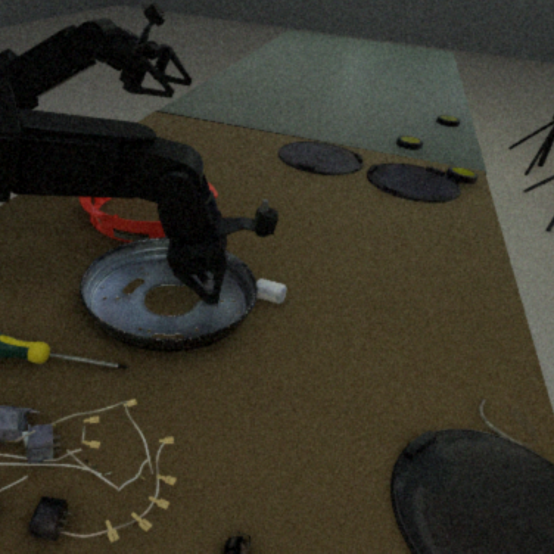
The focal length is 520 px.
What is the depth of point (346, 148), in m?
1.328
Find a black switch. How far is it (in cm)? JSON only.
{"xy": [47, 514], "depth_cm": 43.5}
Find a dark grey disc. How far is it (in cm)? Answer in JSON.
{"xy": [391, 179], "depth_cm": 116.9}
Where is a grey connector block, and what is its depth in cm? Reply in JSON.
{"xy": [33, 442], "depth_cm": 49.1}
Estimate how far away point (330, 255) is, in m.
0.870
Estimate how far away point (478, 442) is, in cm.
55.9
